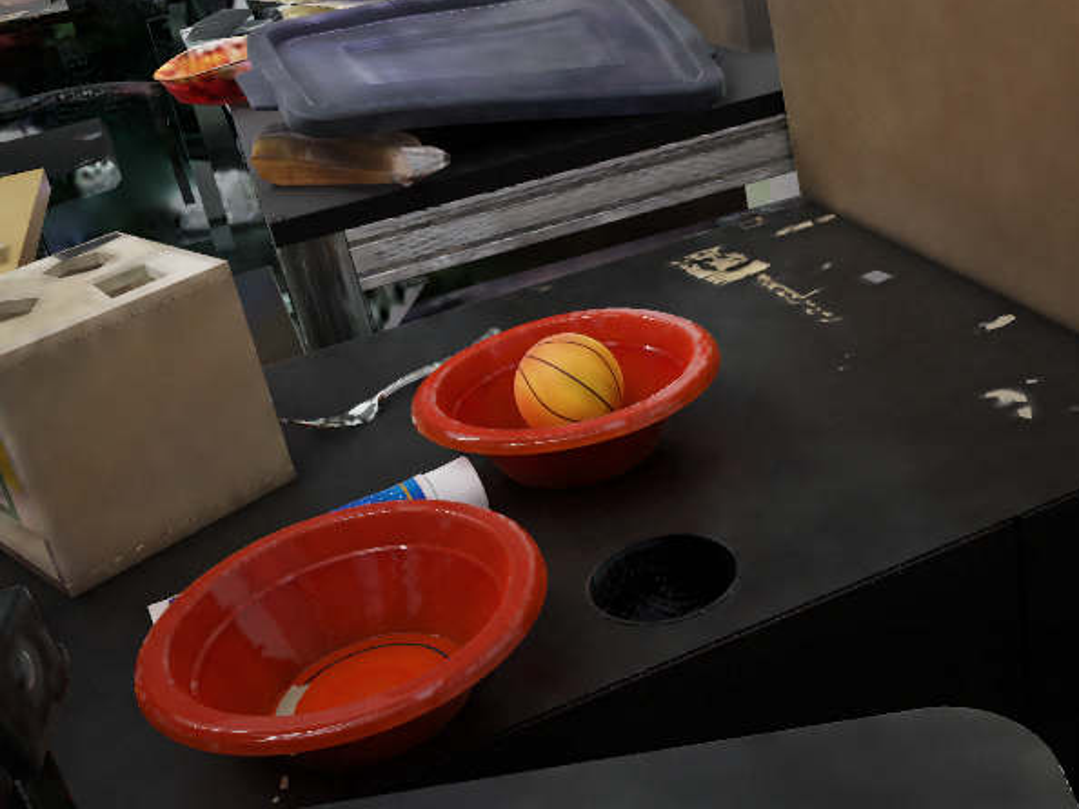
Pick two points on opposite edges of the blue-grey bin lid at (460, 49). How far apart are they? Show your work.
Real size ≈ 37.3 cm
Edges: (250, 66), (701, 31)
Apparent size = √((701 - 250)² + (66 - 31)²) = 452 px
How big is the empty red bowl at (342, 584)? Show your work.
Real size ≈ 16.9 cm
Edges: (139, 708), (546, 573)
Apparent size = √((546 - 139)² + (708 - 573)²) = 429 px
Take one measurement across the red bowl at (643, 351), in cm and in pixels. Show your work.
Real size ≈ 16.4 cm
Edges: (425, 436), (720, 362)
Apparent size = √((720 - 425)² + (436 - 362)²) = 304 px
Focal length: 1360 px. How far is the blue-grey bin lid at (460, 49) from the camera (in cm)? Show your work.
Distance = focal length × real size / apparent size = 1360 × 37.3 / 452 = 112.2 cm
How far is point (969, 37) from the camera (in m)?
0.835
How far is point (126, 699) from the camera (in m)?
0.636
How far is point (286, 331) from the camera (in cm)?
125.3
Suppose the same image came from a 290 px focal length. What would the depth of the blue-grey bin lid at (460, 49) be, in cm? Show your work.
Distance = focal length × real size / apparent size = 290 × 37.3 / 452 = 23.9 cm
